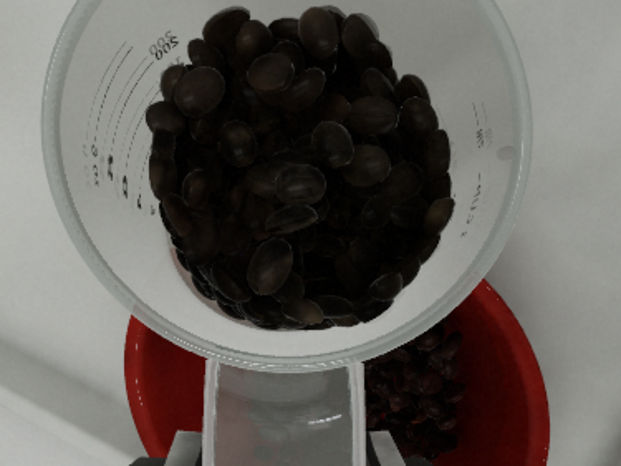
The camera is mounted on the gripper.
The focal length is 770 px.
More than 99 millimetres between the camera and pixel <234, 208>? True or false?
True.
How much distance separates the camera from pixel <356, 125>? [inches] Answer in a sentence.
In this image, the depth of pixel <356, 125> is roughly 6.5 inches.
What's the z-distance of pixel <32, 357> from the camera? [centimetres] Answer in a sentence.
The camera sees pixel <32, 357> at a depth of 39.4 centimetres.
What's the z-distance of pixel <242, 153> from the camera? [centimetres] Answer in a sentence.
The z-distance from the camera to pixel <242, 153> is 16.4 centimetres.
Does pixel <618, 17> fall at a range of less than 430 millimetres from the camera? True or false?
True.
